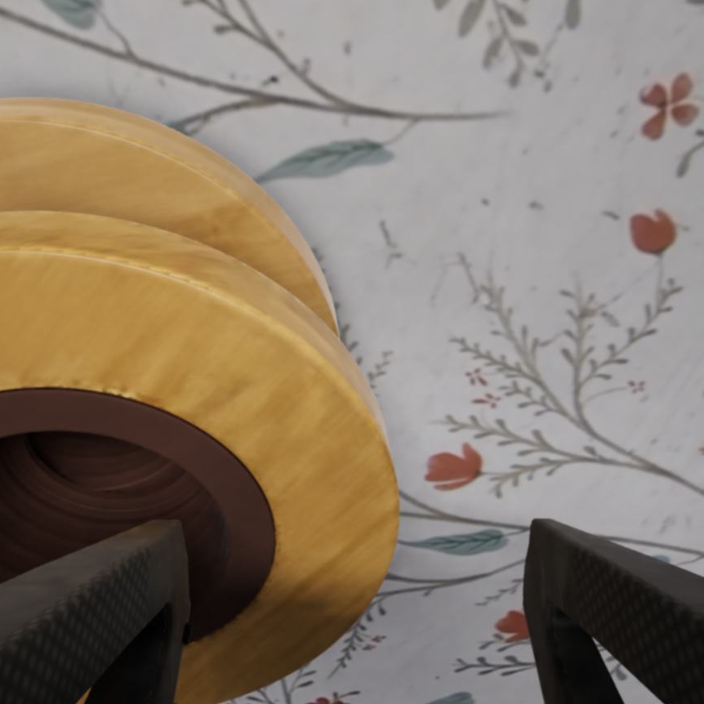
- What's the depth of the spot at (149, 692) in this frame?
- 7.8 centimeters.
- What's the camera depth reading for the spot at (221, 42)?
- 11.8 centimeters.
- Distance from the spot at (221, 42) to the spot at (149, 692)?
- 10.1 centimeters.
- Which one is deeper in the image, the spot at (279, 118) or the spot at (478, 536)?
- The spot at (478, 536).
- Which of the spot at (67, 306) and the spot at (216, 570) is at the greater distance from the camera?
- The spot at (216, 570).
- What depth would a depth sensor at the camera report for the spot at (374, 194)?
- 13.6 centimeters.
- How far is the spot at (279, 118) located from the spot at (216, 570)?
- 8.1 centimeters.
